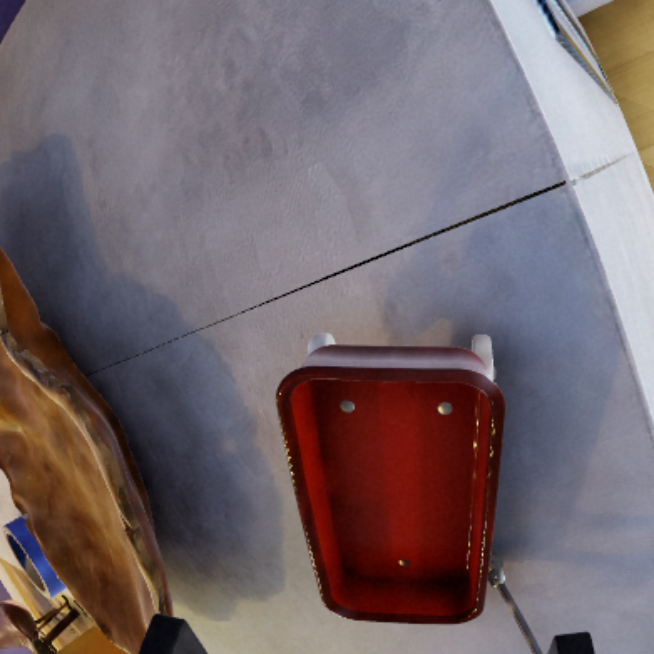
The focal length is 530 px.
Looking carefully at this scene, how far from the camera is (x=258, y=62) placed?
0.163 m

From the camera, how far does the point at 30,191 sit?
0.280 meters

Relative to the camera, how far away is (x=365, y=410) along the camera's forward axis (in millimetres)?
134

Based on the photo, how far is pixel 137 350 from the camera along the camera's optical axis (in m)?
0.251

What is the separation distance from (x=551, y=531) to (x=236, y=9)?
8.14 inches

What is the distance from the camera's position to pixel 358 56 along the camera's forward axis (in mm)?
142

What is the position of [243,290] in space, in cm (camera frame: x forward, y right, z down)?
(19.6, -3.1, -1.3)

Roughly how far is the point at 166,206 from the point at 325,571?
0.487 ft

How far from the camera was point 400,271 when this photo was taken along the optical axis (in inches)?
6.16

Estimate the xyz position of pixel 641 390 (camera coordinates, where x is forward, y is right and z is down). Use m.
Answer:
(0.126, 0.084, 0.020)

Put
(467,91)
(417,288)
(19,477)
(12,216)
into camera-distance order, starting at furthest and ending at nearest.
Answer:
(19,477) > (12,216) > (417,288) > (467,91)

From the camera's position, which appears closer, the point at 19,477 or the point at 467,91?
the point at 467,91

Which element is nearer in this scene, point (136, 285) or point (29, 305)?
point (136, 285)

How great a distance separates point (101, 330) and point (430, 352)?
0.207 m

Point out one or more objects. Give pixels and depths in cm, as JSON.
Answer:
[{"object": "red toy wagon", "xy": [424, 549], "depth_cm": 15.7}]

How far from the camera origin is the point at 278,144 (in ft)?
0.550

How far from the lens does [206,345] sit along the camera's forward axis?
0.218 m

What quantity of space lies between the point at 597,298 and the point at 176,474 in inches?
8.76
